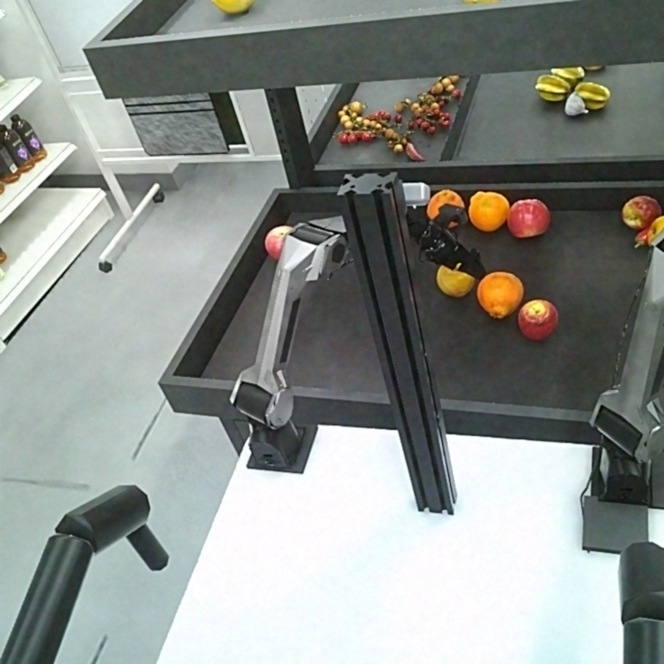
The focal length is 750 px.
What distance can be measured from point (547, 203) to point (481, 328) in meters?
0.44

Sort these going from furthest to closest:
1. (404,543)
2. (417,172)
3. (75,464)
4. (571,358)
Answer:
(75,464), (417,172), (571,358), (404,543)

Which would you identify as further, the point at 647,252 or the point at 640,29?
the point at 647,252

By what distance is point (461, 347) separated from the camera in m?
1.61

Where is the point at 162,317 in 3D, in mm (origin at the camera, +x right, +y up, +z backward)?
(-685, 58, -3042)

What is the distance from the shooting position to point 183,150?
305.2cm

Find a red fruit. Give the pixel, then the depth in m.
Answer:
(646, 213), 1.703 m

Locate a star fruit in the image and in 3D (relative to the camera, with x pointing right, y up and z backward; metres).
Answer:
(595, 96), at (0.745, 0.667, -2.123)

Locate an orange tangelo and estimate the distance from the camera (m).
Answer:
(504, 295), 1.592 m

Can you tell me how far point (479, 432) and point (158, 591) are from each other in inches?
47.17

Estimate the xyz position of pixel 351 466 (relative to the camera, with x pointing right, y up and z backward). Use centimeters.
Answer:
(3.4, -23.8, -133.0)

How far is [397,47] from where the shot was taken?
1.18m

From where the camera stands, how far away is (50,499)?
2490mm

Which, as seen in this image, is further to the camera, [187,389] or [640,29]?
[187,389]

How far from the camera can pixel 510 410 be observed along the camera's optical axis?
1.38 m

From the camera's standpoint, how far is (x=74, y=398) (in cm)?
281.6

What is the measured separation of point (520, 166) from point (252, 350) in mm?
840

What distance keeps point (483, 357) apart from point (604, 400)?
492mm

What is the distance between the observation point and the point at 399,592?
1.14m

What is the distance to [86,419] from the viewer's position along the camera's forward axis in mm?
2719
